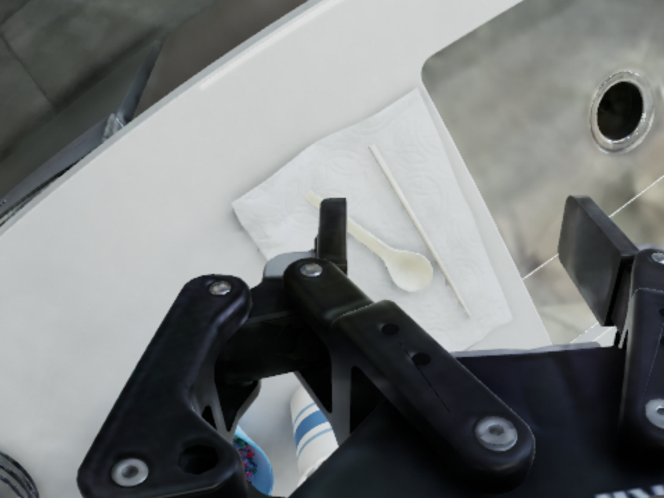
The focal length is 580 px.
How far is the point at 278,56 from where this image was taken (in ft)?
1.39

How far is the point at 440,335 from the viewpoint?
58.5 cm

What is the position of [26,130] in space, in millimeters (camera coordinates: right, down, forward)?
(-702, -261, 1196)

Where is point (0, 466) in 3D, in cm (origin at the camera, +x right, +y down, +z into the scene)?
(-35.1, 23.2, 52.2)

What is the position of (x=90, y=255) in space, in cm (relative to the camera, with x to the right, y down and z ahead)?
(-20.3, 0.7, 46.3)

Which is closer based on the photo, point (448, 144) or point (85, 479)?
point (85, 479)

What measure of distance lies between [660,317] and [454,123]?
604 mm

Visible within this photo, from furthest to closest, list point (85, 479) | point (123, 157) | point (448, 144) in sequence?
point (448, 144) > point (123, 157) > point (85, 479)

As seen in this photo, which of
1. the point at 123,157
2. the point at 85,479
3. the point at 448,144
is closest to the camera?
the point at 85,479

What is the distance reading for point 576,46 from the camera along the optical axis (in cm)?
65.6

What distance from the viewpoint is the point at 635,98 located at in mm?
738

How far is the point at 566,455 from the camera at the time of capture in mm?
75

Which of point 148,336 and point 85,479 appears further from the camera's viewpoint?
point 148,336

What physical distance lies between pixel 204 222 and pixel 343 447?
1.340 feet

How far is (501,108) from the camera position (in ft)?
2.21

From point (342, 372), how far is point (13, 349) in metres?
0.49

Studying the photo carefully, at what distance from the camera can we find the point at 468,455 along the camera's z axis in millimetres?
71

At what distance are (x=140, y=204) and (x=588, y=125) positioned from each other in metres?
0.58

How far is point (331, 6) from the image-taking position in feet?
1.36

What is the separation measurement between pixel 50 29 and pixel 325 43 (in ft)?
3.17

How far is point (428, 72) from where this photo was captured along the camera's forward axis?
63.1 centimetres

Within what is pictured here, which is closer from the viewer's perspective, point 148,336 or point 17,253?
point 17,253
